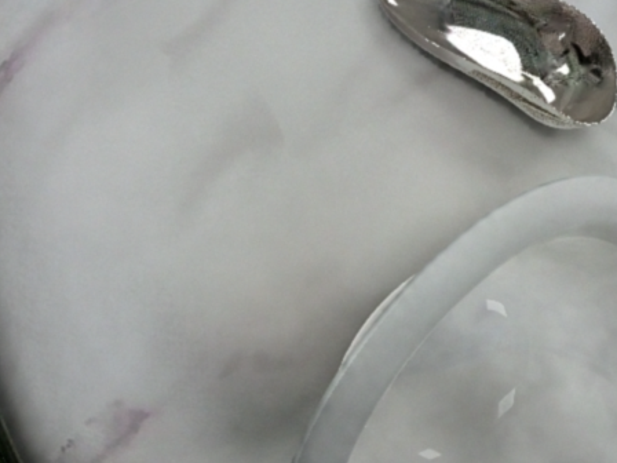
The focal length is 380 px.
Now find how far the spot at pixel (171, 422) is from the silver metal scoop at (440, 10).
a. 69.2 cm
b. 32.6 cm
b
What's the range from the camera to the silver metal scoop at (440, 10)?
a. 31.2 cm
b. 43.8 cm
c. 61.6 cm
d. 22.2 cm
d
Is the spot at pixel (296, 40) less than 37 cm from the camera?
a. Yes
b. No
a
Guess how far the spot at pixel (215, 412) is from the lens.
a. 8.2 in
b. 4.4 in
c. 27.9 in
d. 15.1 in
a
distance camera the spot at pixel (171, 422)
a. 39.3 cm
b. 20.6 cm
b
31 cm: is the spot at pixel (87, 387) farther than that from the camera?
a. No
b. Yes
a
